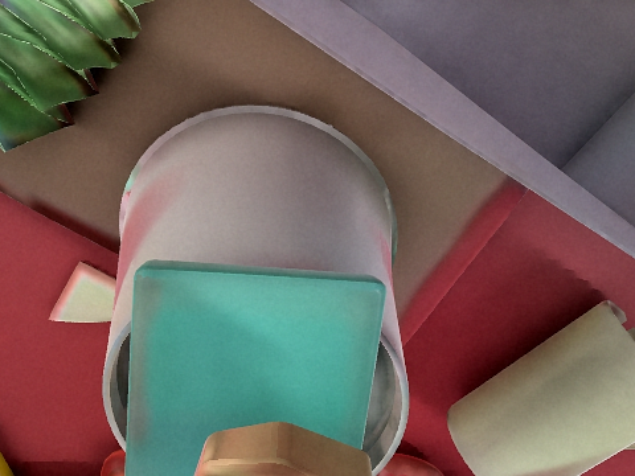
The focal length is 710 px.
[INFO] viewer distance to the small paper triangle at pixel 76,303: 207mm
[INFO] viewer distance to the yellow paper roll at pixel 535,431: 192mm
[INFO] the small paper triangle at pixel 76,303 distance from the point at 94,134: 53mm
